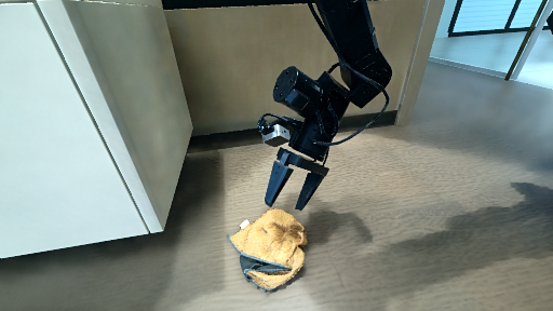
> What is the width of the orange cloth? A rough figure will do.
13 cm.
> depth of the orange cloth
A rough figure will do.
40 cm.
